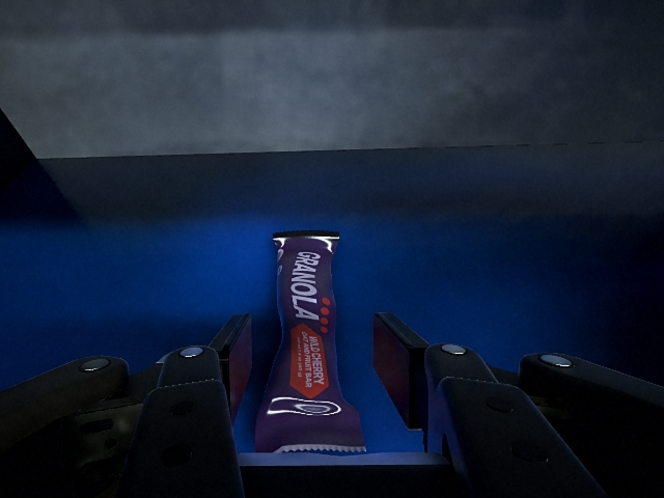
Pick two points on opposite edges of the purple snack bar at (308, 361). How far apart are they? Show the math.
Real span ≈ 13.9 cm
Endpoints: (307, 230), (310, 448)
Apparent span = sqrt((310 - 307)^2 + (448 - 230)^2) = 218 px
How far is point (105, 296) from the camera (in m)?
0.215
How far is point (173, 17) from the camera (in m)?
0.257
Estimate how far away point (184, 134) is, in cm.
33.3
